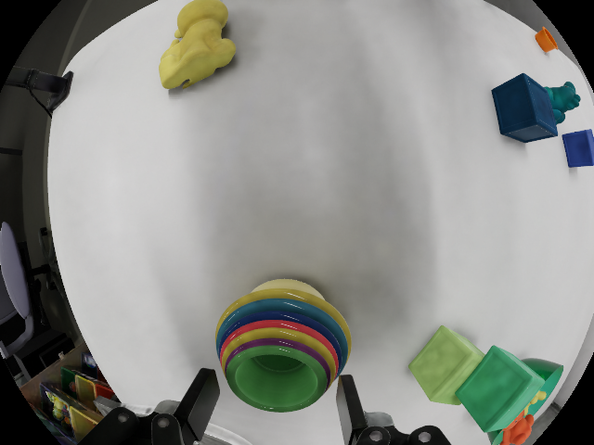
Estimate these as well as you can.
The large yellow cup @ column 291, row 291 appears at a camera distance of 4.7 inches.
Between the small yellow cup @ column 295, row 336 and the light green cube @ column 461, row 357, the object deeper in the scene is the light green cube.
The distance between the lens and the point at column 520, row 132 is 5.2 inches.
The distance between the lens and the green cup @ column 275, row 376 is 5.0 inches.
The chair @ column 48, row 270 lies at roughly 25.0 inches from the camera.
